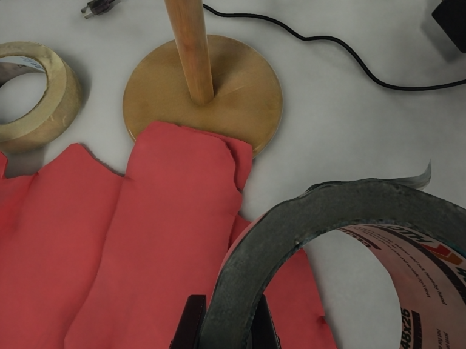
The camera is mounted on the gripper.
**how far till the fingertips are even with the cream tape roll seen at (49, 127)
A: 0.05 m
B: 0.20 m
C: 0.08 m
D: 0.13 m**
D

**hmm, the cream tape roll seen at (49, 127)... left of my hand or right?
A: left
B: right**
A

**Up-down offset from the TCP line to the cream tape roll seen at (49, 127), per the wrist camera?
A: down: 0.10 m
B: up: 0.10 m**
B

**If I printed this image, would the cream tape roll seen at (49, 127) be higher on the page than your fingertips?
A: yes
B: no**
A

